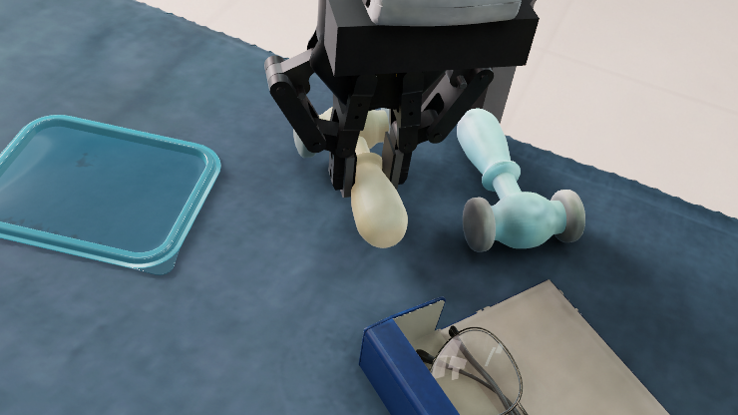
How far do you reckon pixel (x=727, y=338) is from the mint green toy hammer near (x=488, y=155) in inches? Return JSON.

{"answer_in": 7.5}

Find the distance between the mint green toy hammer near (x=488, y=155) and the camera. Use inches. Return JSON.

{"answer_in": 20.3}

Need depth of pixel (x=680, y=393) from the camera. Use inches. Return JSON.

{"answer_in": 16.8}

